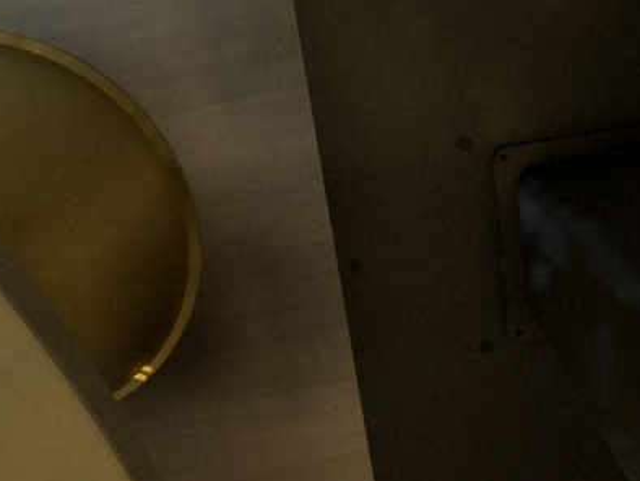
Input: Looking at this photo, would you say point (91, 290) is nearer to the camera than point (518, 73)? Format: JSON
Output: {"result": false}
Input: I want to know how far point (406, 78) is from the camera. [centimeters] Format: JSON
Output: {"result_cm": 66.8}
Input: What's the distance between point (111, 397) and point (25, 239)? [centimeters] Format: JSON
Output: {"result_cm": 51.2}
